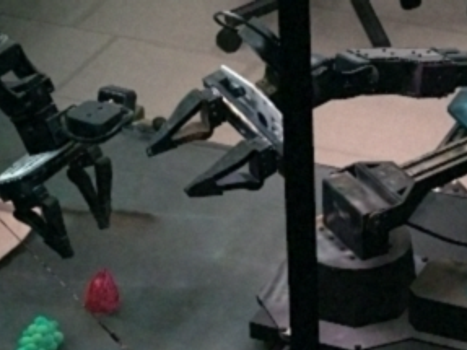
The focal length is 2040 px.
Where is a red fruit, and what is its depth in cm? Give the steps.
Pixel: (98, 303)
Opposite edges: (102, 269), (102, 314)
Span in pixels = 314 − 269 = 45 px
Actual span ≈ 5.2 cm
Distance from the camera = focal length × actual span / span in pixels = 2040 × 5.2 / 45 = 235.7 cm
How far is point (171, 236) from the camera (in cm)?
244.7
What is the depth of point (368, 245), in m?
2.187
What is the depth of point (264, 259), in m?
2.406
